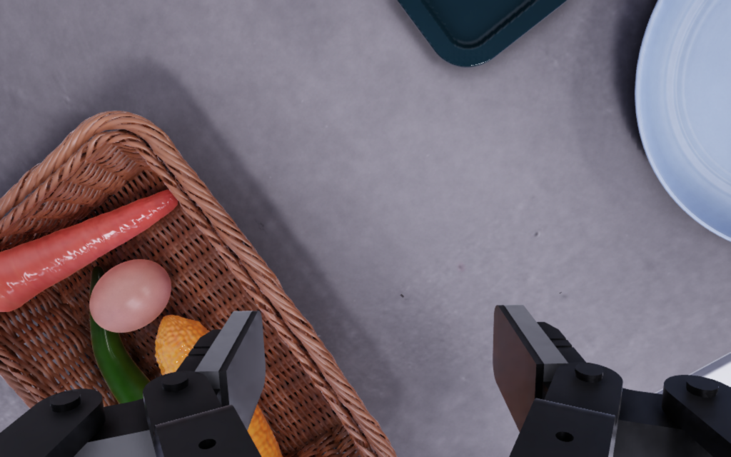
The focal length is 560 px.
[request] Where is the pinkish brown egg left-right relative to the gripper fingers, and how far? Tell me briefly.
[reply] Roughly 151mm to the left for the pinkish brown egg.
[request] how much sideways and how much vertical for the gripper to target pixel (243, 106)
Answer in a sentence.
[reply] Move 82mm to the left and 59mm up to align with pixel (243, 106).
[request] Is the orange red carrot at pixel (43, 265) beyond where the jaws end up after a 120mm advance along their pointing direction?
[reply] yes
[request] remaining TCP advance to the pinkish brown egg? Tell me briefly.
[reply] About 188mm, forward only.
[request] left or right for the orange red carrot at pixel (43, 265)
Tell me briefly.
[reply] Left, judging by the image.
[request] How far does the TCP still need to travel forward to reach the level of pixel (624, 271)? Tell me briefly.
[reply] 195mm from the fingertips.
[request] Shift the hand to face pixel (11, 96): how much over and up or down? Answer in a sentence.
[reply] Adjust 247mm to the left and 65mm up.
[request] right shift needed to reach pixel (624, 271)?
[reply] yes
